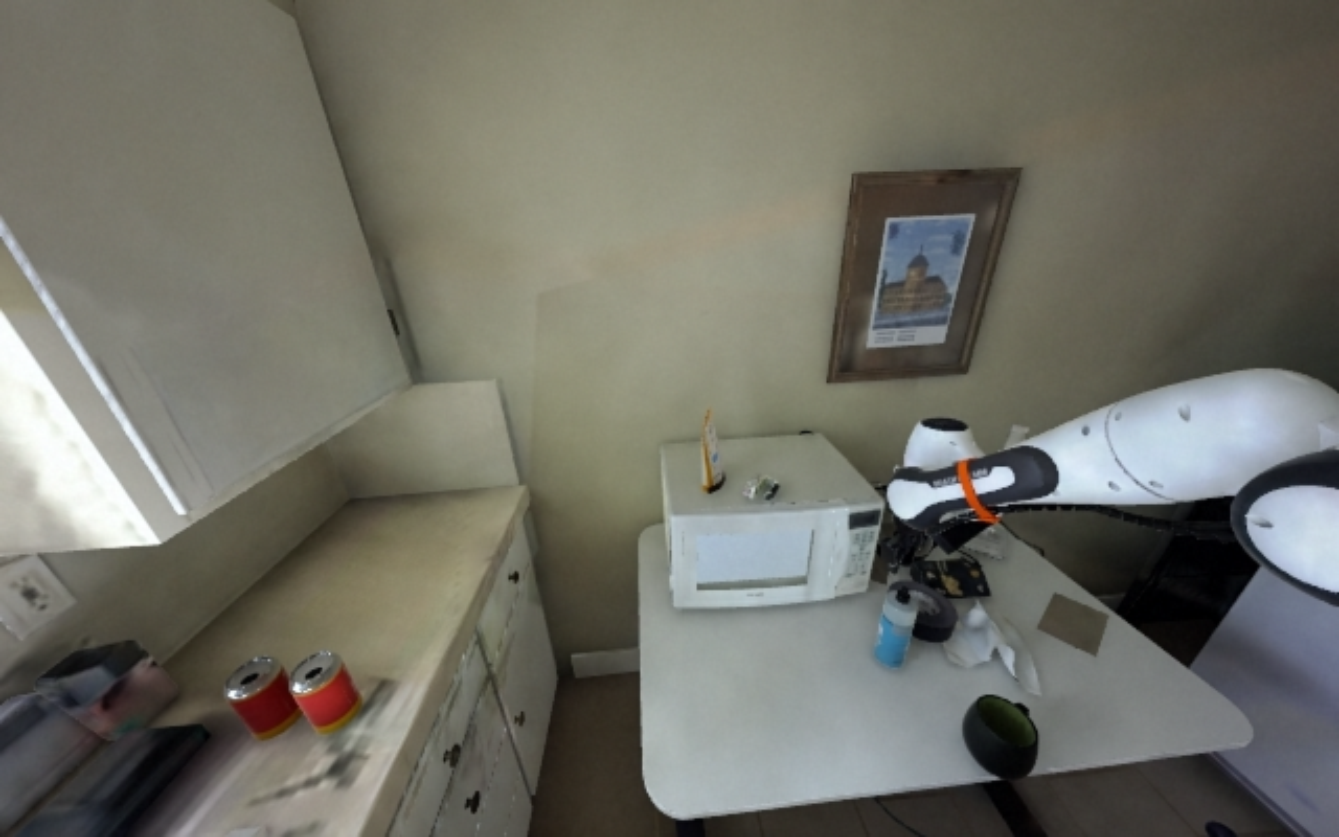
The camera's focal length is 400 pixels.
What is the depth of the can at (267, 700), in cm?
63.3
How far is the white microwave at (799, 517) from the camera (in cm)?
97.2
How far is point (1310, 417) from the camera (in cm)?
30.7
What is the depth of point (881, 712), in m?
0.833
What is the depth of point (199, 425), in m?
0.595
